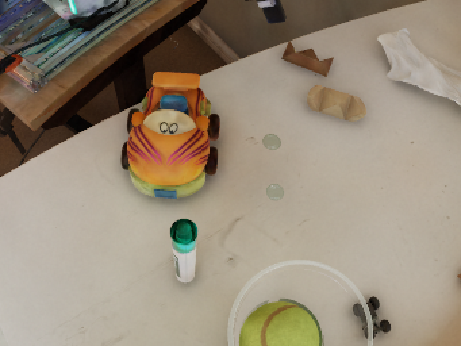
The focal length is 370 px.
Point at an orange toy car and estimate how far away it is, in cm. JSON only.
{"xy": [166, 161], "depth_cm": 32.8}
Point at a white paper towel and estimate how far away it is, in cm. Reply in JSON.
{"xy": [433, 80], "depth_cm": 43.6}
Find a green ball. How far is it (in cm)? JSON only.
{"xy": [284, 337], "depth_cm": 25.3}
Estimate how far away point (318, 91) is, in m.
0.41
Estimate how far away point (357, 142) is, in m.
0.41
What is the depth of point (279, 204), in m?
0.37
